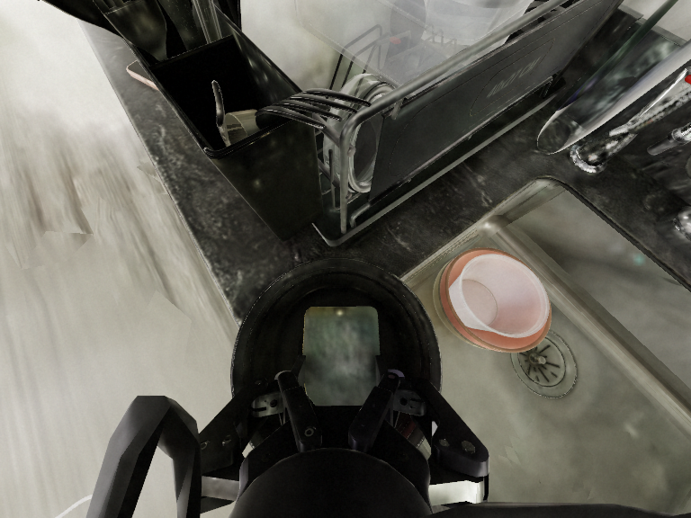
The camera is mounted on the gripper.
Checking: how far is pixel (360, 438) from the sink basket strainer @ (549, 371)?
A. 47.0cm B. 24.1cm
=> A. 47.0cm
Let me know the depth of the sink basket strainer @ (549, 371).
A. 36.5cm B. 20.0cm
=> A. 36.5cm
What distance separates the dark fork @ (273, 115) from pixel (310, 99)?
A. 3.2cm B. 6.7cm
=> A. 3.2cm
Estimate the distance between the camera and pixel (260, 339).
A. 74.9cm B. 37.8cm C. 19.1cm
=> C. 19.1cm
What's the range from the camera to pixel (627, 34)?
A. 25.9cm B. 18.4cm
=> A. 25.9cm
At what distance from the camera does the black dish rack @ (491, 106) appear?
A. 2.4cm B. 20.5cm C. 4.9cm D. 10.0cm
=> B. 20.5cm
Identify whichever of the dark fork @ (273, 115) and pixel (427, 152) lies farther from the camera.
A. the dark fork @ (273, 115) B. pixel (427, 152)
=> B. pixel (427, 152)
